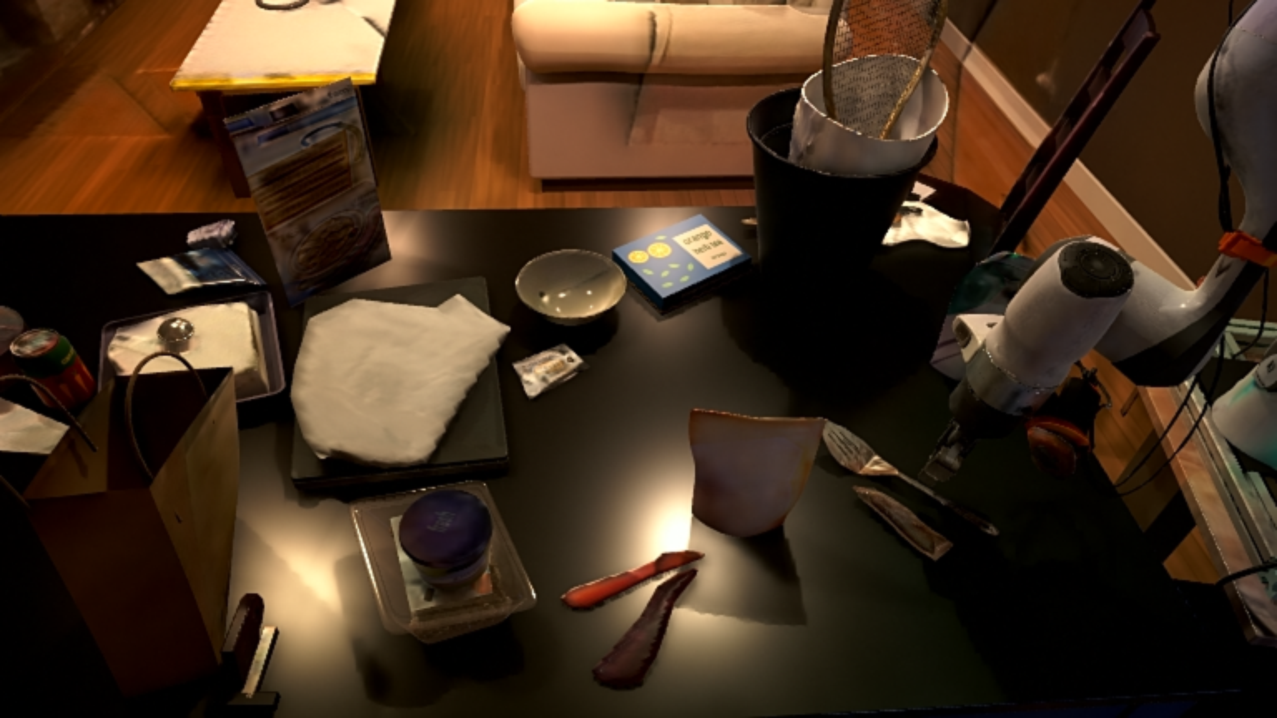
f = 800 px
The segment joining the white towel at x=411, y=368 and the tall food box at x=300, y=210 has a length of 31.6 cm.
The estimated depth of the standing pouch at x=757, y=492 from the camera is 91.6 cm.
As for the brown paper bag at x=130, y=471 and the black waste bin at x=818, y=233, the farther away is the black waste bin.
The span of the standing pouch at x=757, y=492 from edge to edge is 12.9 cm.
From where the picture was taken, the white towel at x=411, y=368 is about 109.7 cm away.
